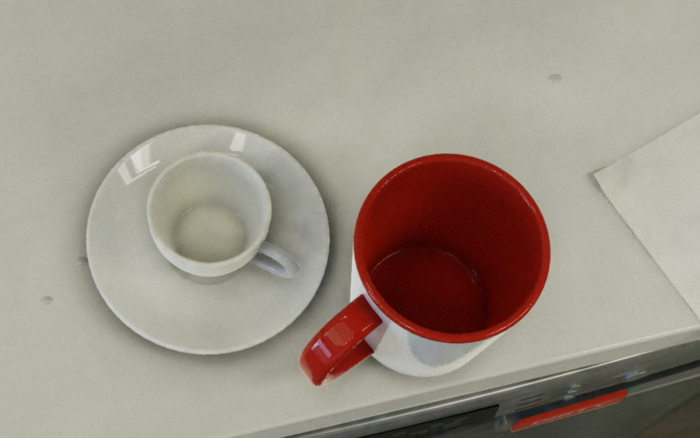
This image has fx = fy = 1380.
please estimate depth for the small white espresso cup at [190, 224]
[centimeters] approximately 74 centimetres
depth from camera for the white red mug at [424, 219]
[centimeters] approximately 72 centimetres
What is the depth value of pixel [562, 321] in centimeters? approximately 75 centimetres
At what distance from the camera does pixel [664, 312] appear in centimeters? approximately 76 centimetres
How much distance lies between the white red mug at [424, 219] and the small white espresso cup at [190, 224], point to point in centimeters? approximately 13 centimetres
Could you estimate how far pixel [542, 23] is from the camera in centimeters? approximately 81 centimetres
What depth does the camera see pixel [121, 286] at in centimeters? approximately 72 centimetres
